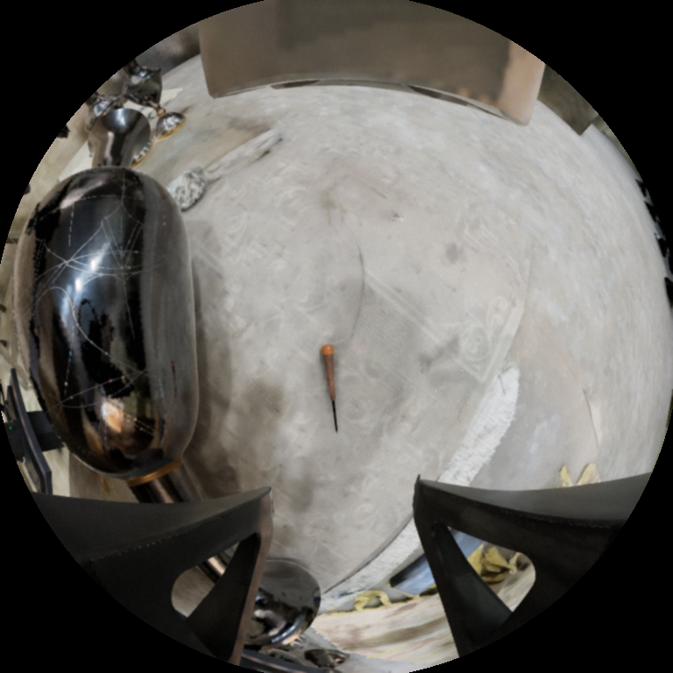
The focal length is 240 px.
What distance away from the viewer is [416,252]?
0.922 ft

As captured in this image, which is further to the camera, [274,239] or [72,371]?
[274,239]

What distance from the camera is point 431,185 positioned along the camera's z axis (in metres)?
0.29

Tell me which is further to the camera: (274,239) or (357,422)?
(274,239)

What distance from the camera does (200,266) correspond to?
280mm

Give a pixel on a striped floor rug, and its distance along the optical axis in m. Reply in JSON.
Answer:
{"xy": [384, 599], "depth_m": 0.214}

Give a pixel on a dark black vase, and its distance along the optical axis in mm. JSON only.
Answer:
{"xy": [93, 359], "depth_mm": 92}

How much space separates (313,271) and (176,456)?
0.25 m

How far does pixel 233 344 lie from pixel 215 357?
31 millimetres

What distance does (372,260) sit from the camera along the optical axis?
0.28 meters

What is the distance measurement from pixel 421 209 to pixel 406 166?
91mm

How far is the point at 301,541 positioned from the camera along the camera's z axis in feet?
0.77

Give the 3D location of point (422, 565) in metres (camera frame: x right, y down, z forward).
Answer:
(0.126, 0.335, 0.213)

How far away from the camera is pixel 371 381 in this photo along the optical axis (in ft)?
0.86

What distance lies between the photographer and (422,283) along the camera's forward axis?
27.5cm

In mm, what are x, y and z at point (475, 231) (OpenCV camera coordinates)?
(205, -155, 285)

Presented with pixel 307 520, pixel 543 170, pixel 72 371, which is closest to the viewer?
pixel 72 371

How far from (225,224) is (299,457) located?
325mm

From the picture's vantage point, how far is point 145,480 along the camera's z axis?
4.95 inches
